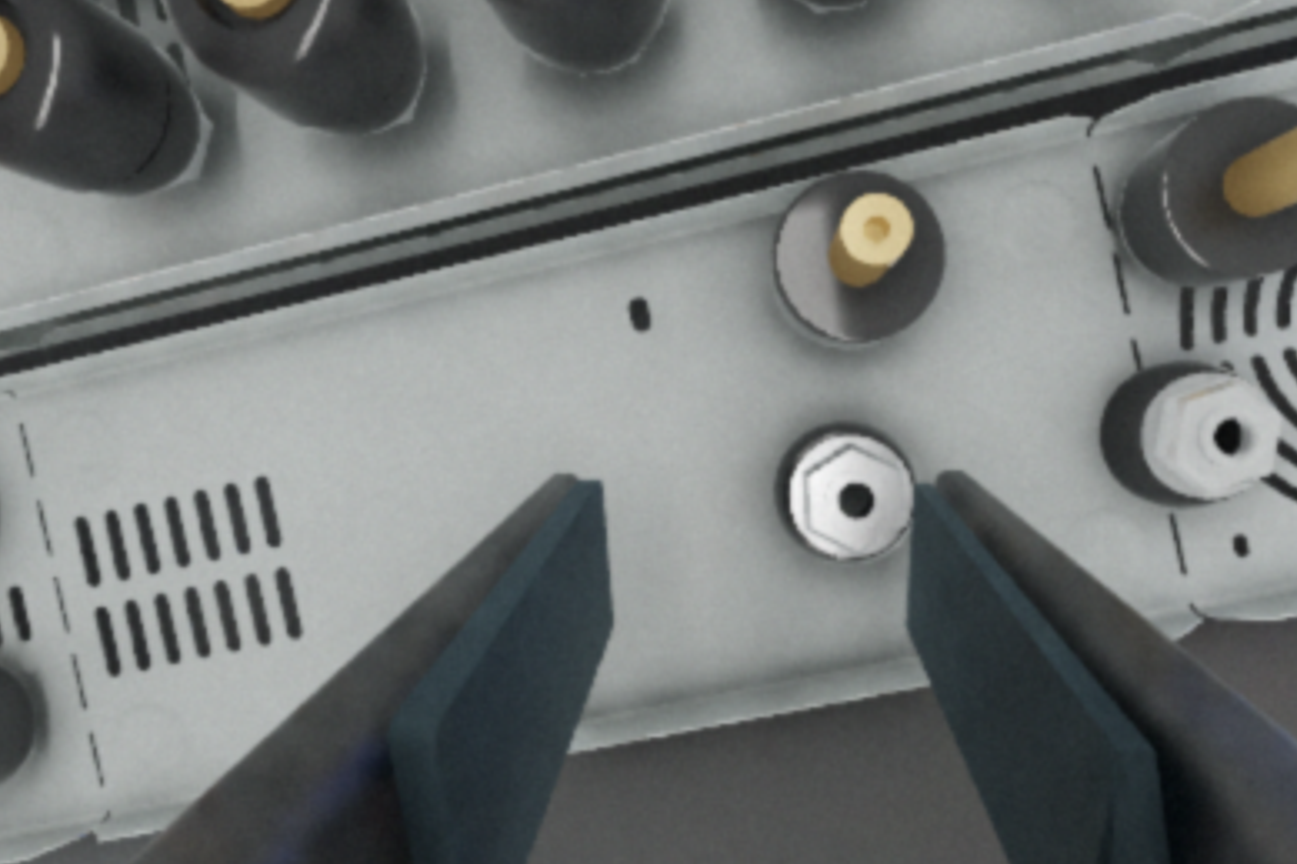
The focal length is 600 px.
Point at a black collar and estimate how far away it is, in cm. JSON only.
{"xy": [835, 535], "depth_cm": 11.3}
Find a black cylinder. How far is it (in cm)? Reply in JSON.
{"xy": [115, 98], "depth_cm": 9.5}
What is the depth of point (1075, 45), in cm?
10.3
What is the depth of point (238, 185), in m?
0.120
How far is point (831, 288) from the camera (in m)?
0.110
